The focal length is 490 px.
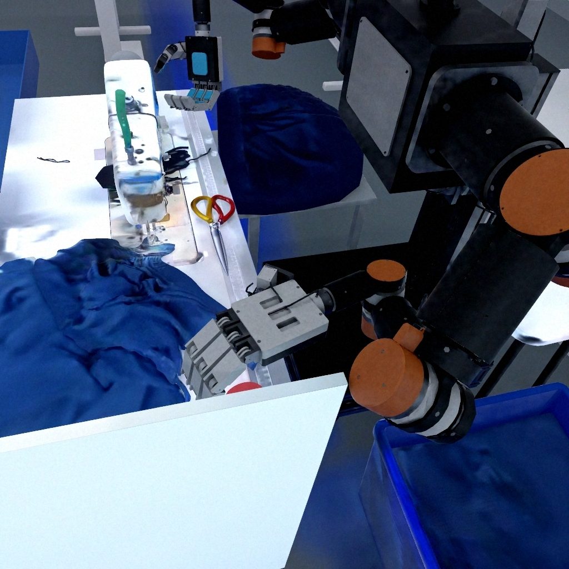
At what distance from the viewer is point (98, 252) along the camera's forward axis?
1043 millimetres

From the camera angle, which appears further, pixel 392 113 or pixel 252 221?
pixel 252 221

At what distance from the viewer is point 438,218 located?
1.27 m

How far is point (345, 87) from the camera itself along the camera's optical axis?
1078 millimetres

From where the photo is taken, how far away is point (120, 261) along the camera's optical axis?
1.03 metres

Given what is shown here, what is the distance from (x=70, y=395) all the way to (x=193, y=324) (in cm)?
24.9

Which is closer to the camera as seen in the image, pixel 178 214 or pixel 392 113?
pixel 392 113

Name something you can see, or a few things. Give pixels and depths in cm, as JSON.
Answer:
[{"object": "blue garment", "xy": [153, 307], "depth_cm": 94.8}, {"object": "white sewing machine", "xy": [134, 196], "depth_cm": 95.1}]

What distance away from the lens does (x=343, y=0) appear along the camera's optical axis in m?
1.08

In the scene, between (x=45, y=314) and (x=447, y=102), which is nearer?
(x=447, y=102)

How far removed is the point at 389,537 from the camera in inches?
49.30

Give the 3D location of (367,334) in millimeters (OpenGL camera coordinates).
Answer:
(147, -88, -880)

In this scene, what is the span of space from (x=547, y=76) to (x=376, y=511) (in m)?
1.11

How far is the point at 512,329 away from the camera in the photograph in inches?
23.05

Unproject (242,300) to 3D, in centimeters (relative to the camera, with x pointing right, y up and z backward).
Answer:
(-6.3, -2.5, -74.2)

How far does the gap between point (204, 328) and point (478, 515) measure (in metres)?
0.87

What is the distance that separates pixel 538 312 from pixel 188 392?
1095 millimetres

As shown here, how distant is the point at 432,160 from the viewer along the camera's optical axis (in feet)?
2.83
